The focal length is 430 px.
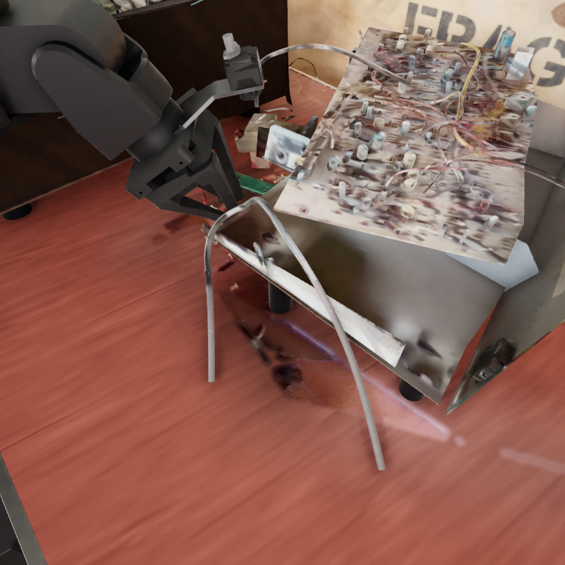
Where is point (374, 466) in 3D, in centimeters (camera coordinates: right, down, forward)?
(6.0, 12.0, 28.3)

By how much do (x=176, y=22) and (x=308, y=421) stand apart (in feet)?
1.294

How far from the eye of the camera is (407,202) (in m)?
0.311

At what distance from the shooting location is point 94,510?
0.269m

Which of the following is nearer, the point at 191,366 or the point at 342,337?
the point at 342,337

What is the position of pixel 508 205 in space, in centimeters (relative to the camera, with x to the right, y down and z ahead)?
(16.3, -5.5, 31.2)

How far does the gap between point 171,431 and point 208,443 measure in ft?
0.091

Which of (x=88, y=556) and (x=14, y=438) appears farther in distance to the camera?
(x=14, y=438)

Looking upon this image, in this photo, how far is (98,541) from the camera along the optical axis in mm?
258

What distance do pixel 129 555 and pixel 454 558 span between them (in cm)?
18.7

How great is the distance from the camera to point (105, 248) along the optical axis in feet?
1.396

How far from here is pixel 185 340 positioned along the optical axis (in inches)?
13.83

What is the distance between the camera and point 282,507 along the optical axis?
268 millimetres

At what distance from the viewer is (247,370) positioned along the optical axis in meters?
0.332

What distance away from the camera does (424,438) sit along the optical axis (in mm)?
295

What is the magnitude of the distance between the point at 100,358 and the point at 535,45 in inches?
24.51

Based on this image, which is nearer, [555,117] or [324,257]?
[324,257]
